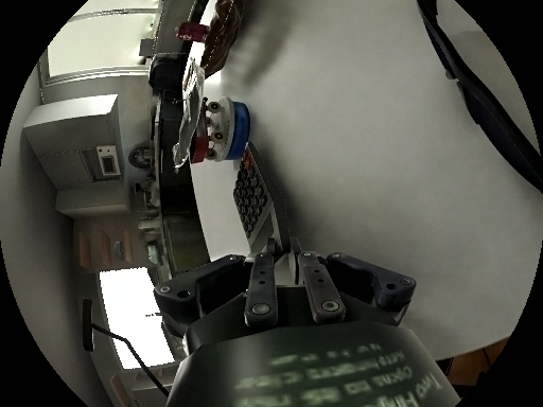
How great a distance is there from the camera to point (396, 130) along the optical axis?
95 mm

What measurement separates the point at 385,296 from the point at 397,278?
1.6cm

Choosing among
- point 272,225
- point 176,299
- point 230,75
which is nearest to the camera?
point 176,299

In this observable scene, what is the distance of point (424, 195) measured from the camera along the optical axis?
8.4 cm

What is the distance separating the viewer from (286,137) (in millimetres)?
185

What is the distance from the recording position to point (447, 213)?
0.239 feet

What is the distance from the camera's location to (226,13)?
10.91 inches

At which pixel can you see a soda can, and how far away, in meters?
(193, 34), 0.370 meters

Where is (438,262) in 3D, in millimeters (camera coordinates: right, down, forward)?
(98, 35, 76)

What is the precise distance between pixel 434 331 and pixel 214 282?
0.479 ft

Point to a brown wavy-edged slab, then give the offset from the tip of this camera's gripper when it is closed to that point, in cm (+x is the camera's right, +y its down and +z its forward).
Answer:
(217, 49), offset (-9.9, -29.9, 7.2)

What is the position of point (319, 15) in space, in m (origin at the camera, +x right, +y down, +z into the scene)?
(0.049, -0.191, 0.118)

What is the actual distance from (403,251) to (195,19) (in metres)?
1.979

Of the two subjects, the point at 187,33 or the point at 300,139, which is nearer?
the point at 300,139

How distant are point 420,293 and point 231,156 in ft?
0.887

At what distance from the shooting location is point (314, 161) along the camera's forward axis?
15.8 cm

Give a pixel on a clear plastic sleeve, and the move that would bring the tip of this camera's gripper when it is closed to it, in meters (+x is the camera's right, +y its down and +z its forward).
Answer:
[199,75], offset (-0.080, -0.166, -0.014)

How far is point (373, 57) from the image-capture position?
3.67 inches

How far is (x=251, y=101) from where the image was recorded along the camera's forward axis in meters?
0.240

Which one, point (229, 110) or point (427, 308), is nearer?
point (427, 308)

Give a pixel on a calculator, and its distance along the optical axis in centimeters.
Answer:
(260, 189), 18.8 centimeters
